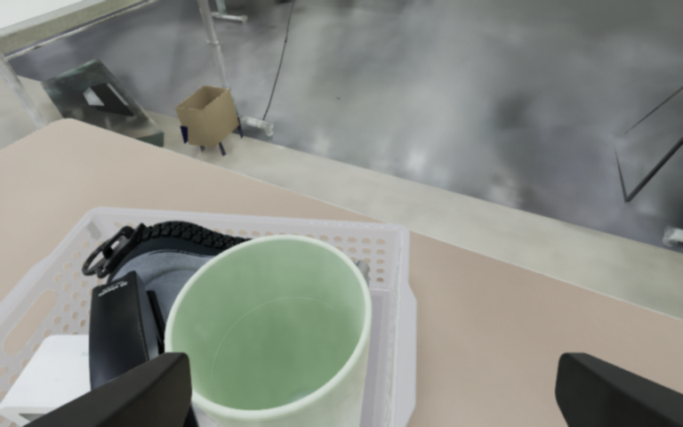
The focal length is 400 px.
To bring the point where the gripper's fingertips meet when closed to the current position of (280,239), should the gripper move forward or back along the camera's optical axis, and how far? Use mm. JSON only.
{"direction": "forward", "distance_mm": 123}

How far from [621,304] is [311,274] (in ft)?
0.952

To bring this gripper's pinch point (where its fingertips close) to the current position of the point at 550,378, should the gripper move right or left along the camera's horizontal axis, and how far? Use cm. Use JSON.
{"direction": "right", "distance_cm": 15.1}

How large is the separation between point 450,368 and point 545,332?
0.088 metres

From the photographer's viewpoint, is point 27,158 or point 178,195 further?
point 27,158

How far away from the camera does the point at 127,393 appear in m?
0.058

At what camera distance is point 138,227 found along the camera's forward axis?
306mm

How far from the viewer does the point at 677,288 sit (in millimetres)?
1361

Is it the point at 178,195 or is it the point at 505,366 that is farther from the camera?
the point at 178,195

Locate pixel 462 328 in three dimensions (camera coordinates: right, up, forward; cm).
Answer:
(10.1, -9.7, 33.4)

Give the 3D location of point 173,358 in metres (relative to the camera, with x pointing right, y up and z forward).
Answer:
(-0.030, -0.026, 0.070)

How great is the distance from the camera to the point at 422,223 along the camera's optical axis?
1.657 m

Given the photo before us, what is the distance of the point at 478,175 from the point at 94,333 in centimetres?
183.6

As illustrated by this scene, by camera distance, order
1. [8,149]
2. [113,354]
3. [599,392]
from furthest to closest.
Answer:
[8,149]
[113,354]
[599,392]

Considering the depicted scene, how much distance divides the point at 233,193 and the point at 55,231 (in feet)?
0.664

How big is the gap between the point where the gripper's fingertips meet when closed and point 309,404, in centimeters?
7.6

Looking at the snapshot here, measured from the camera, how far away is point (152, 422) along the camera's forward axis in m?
0.061

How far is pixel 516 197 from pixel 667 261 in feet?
1.863

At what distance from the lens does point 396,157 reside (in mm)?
2004

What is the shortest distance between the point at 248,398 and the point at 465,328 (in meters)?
0.185

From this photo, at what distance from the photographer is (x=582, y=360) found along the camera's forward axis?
0.228 ft

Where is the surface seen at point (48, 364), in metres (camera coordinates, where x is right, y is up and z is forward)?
(-0.188, -0.097, 0.254)

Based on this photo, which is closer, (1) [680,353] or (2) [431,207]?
(1) [680,353]

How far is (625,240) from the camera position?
1526mm

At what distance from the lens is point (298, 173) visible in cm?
195.2

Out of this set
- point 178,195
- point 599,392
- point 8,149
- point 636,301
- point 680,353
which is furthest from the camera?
point 636,301

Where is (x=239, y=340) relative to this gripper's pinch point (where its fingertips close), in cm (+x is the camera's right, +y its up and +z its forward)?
(-6.4, -4.0, 14.9)
